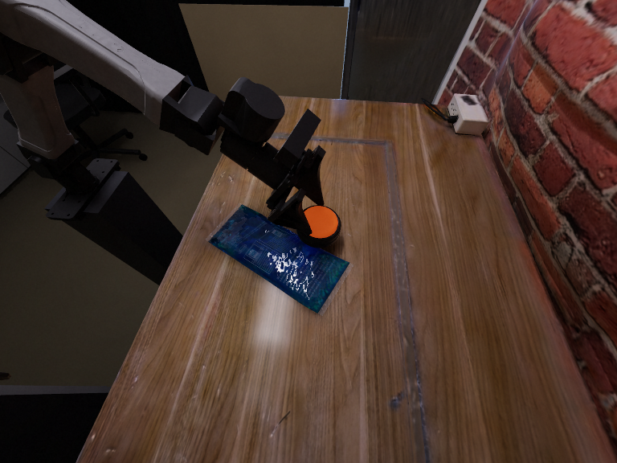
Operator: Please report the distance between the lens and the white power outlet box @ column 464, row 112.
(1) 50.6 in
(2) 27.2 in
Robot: (2)
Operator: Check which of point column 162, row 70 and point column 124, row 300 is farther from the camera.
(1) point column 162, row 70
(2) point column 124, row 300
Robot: (2)
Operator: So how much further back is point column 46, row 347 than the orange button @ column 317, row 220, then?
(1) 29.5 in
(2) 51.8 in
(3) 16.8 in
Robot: (1)
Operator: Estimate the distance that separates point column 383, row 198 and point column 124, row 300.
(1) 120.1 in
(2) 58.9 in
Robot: (2)
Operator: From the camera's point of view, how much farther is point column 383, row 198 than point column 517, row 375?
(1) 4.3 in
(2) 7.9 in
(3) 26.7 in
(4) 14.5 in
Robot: (2)
